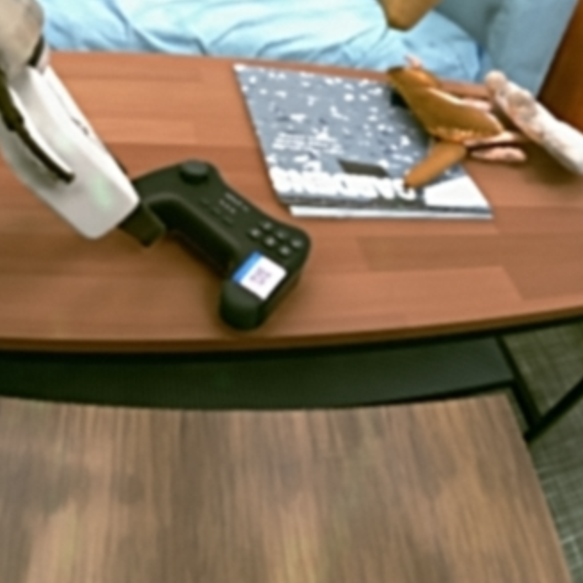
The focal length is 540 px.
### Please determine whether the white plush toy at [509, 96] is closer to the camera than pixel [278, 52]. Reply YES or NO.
YES

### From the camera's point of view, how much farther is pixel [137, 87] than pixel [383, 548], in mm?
378

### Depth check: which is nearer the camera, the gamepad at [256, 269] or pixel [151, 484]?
pixel [151, 484]

